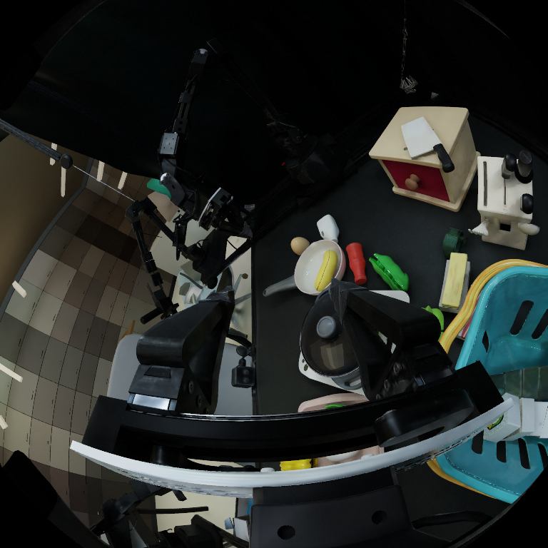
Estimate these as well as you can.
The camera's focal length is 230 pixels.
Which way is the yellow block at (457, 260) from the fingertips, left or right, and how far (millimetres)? About 246 millimetres right, I think.
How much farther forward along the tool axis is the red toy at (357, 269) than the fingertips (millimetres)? The red toy at (357, 269) is 192 millimetres ahead.
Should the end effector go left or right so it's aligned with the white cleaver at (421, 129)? Right for the white cleaver at (421, 129).
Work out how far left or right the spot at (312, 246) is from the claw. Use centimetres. Best guess: 9.2 centimetres right.
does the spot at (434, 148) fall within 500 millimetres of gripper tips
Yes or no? yes
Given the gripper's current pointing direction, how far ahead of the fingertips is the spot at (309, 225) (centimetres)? Still 41.8 centimetres.
